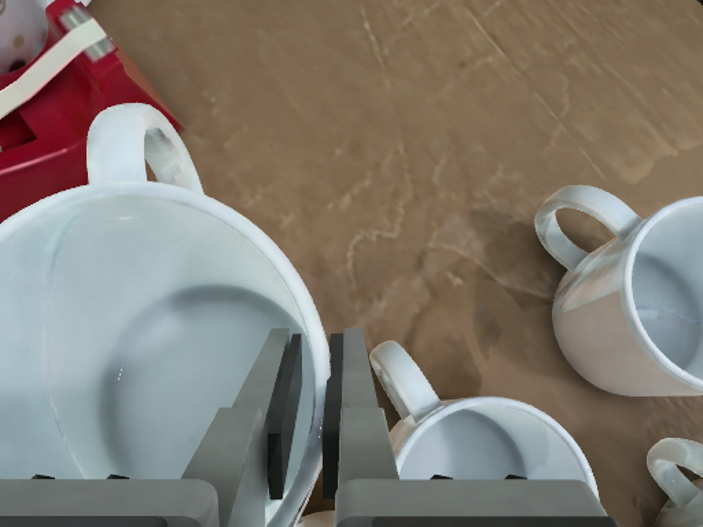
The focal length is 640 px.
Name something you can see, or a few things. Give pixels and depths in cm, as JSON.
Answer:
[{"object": "mug", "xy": [615, 309], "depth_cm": 27.0}]

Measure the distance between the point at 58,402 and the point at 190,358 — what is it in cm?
4.5

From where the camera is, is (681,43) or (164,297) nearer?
(164,297)

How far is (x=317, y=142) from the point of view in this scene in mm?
377

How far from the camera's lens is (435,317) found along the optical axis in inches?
13.99

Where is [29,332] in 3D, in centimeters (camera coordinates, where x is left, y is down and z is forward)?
(7.8, 1.7, 15.3)

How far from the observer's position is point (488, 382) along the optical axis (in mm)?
348

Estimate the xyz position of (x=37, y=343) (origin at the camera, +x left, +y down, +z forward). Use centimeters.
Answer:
(7.8, 2.0, 15.8)

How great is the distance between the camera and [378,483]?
65mm

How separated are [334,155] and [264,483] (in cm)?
29.1

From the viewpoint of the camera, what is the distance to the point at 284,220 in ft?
1.20

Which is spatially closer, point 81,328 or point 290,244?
point 81,328

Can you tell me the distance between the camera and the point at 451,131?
1.247ft

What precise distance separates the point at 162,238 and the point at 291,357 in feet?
0.17

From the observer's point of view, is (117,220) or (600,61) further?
(600,61)

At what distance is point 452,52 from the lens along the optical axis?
1.284ft

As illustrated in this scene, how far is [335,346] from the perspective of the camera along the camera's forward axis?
13.5 cm

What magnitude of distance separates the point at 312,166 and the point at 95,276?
0.730 ft
